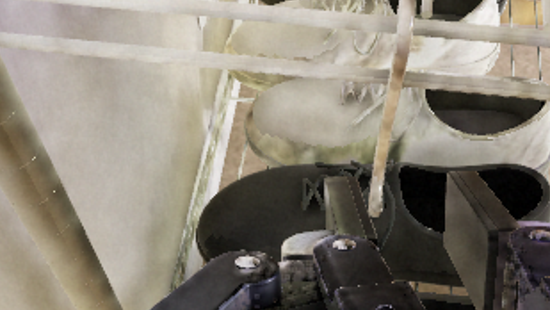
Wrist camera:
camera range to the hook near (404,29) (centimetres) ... 16
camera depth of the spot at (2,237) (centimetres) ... 33
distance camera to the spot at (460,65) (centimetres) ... 70
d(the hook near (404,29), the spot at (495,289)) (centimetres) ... 6
